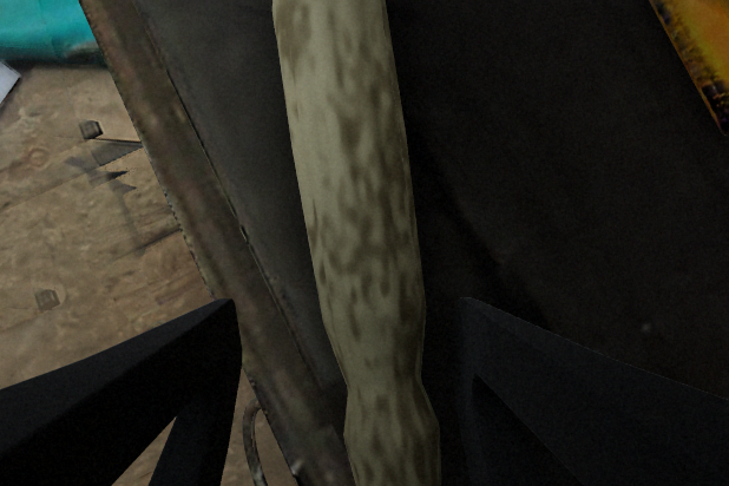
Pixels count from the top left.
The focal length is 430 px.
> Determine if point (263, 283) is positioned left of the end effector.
Yes
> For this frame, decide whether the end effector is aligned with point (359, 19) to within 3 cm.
No
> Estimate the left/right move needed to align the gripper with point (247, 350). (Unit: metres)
Left by 0.027 m
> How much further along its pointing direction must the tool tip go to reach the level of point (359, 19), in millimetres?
22 mm
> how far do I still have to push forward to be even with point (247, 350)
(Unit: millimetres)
25 mm
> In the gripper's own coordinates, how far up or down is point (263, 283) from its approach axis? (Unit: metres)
Down by 0.013 m
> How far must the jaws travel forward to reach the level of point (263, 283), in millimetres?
37 mm
